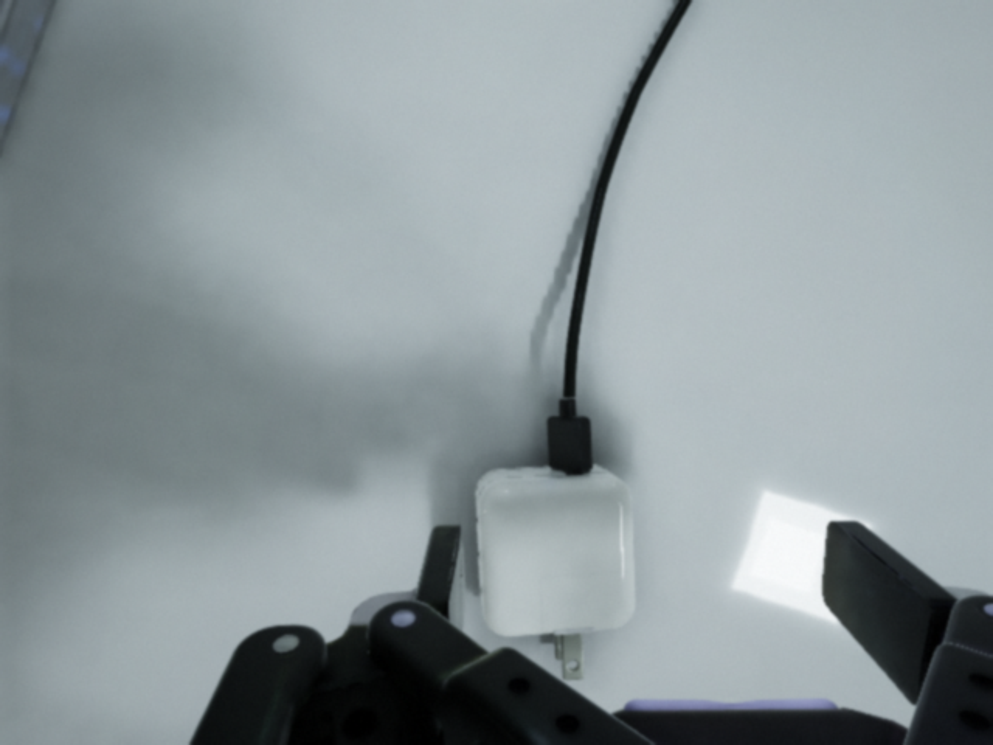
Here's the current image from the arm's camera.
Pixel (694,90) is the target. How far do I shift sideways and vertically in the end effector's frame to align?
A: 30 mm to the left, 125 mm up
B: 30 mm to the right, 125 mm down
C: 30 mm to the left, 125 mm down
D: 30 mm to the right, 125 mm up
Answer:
D
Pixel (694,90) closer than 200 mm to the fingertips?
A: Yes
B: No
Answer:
A
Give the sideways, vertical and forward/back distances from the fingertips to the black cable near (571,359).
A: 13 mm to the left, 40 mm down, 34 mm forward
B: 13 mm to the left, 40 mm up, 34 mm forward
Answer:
B
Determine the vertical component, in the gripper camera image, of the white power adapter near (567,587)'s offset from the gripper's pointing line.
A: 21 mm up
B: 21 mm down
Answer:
B
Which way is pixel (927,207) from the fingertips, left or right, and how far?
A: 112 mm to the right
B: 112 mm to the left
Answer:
A
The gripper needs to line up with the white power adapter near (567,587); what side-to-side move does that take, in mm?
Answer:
15 mm to the left.
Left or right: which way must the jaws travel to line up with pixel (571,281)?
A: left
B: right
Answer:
A
